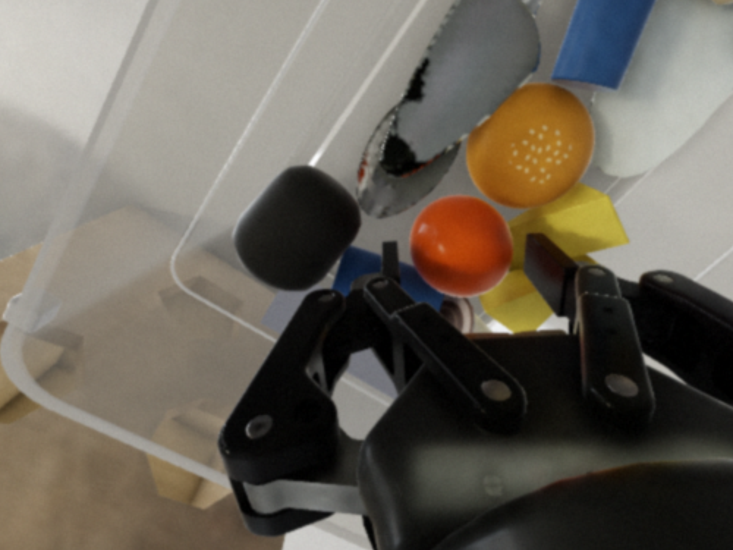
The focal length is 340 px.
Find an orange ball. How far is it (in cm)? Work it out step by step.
Location: (446, 255)
Opposite edges: (409, 246), (513, 246)
Span in the image = 513 - 409 = 104 px
Physical span ≈ 4.7 cm
Distance from the camera = focal length · physical span / span in the image = 340 · 4.7 / 104 = 15.4 cm
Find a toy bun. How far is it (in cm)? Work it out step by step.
Location: (541, 165)
Opposite edges: (497, 110), (570, 188)
Span in the image = √((570 - 497)² + (188 - 110)²) = 107 px
Physical span ≈ 5.4 cm
Distance from the camera = focal length · physical span / span in the image = 340 · 5.4 / 107 = 17.2 cm
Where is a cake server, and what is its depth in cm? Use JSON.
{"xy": [450, 79], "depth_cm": 15.2}
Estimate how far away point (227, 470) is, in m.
0.069
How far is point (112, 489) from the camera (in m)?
0.102
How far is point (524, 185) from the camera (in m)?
0.168
